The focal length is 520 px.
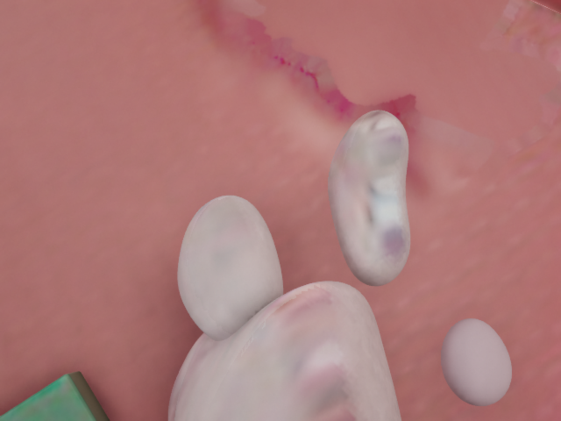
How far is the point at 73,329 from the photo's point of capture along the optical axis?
0.125 m

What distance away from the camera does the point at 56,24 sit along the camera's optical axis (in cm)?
14.4

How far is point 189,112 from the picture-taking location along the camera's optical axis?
14.3cm

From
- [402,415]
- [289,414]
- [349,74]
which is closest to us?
[289,414]

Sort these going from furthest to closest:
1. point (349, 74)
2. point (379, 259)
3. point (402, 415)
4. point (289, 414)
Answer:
point (349, 74) → point (402, 415) → point (379, 259) → point (289, 414)

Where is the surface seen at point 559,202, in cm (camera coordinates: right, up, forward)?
(8.3, 0.2, 15.5)

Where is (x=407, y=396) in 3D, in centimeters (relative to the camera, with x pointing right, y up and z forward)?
(3.2, -4.8, 13.4)

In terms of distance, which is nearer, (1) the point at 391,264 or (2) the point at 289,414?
(2) the point at 289,414

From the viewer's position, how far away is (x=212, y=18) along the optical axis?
152mm

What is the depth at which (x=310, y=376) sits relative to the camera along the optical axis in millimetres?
67

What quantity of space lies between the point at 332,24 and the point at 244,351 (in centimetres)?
11.8

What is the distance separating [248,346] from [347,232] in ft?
0.092

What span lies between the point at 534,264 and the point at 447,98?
54mm

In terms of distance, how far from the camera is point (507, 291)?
0.146 metres

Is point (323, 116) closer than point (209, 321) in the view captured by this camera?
No

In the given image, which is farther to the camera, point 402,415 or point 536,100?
point 536,100

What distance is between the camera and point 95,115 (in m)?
0.139

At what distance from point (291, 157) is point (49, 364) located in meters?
0.080

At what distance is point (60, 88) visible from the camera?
0.139 metres

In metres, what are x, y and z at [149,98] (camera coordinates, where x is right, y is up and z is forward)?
(-0.036, 0.030, 0.143)

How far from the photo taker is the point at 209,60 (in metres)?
0.148

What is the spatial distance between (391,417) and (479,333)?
24mm
